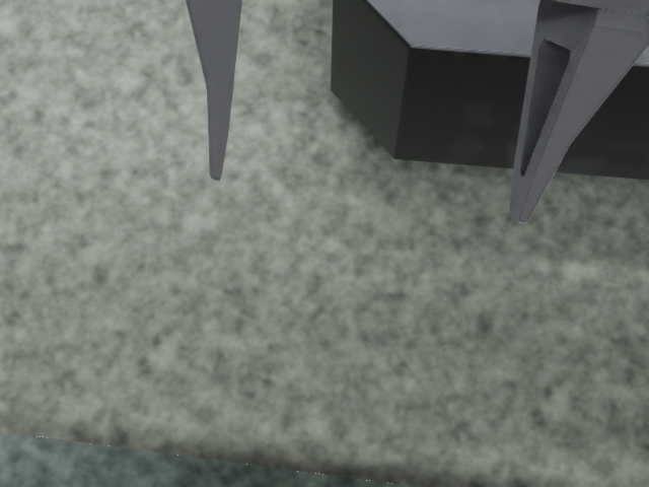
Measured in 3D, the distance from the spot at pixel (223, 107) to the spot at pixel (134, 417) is 76.6 centimeters.
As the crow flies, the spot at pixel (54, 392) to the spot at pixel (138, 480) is 10.6 centimeters.
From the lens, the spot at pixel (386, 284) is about 119.6 centimeters away.
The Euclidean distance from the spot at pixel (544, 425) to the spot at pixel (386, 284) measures 18.0 centimeters.
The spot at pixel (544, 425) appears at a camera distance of 115.6 centimeters.
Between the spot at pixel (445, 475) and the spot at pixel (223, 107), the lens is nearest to the spot at pixel (223, 107).
